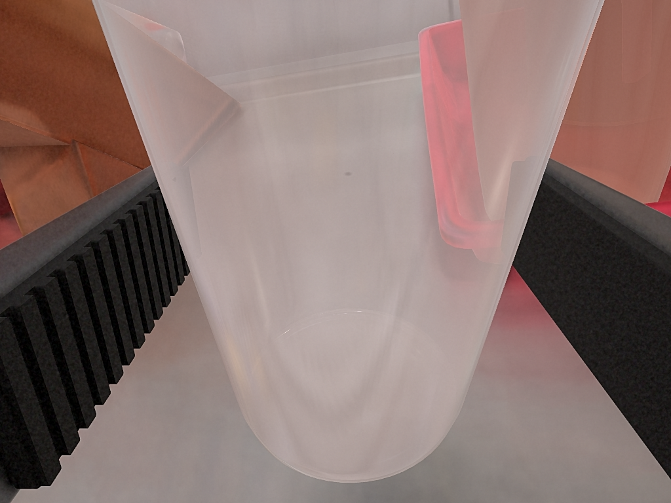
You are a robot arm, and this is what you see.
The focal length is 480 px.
Please report the distance between the lens and the spot at (87, 495). I need it in millimetres. Reply in plain English.
=> 165mm or so.
The spot at (545, 458) is how far from the camera? I need it in millimetres. Reply in plain English.
=> That's 141mm.
Is the spot at (15, 139) less than 400mm away from where the picture was taken?
=> yes
Can you tell how far the spot at (460, 416) is from the camera? I need it in millimetres. Reply in plain English.
=> Around 158mm.
I need to know if the spot at (129, 154) is closer than 200mm to the camera.
=> no
Estimate the distance between the camera and the spot at (167, 386). I need it in millimetres. Reply in plain English.
=> Its depth is about 196mm.
How far away does the spot at (607, 415) sit from the point where this was shot? I need it in millimetres. Reply in plain English.
=> That's 148mm.
What is the direct line distance between the spot at (545, 458) and the spot at (87, 495)? I need it in millimetres. Reply in plain English.
=> I get 151mm.
